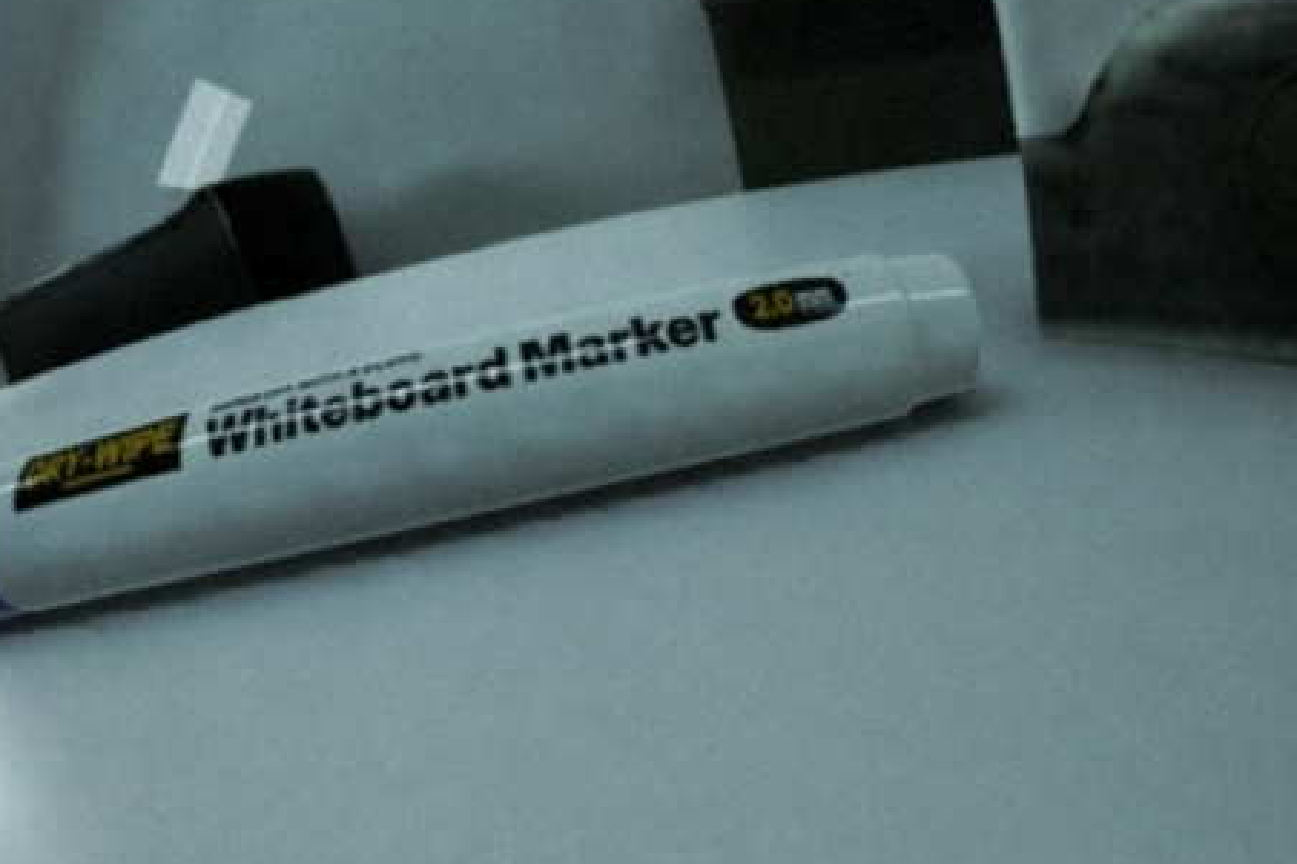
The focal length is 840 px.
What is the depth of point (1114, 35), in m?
0.06
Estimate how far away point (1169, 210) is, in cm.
6.7
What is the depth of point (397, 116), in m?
0.84
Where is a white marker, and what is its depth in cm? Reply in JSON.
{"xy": [334, 475], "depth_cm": 6.4}
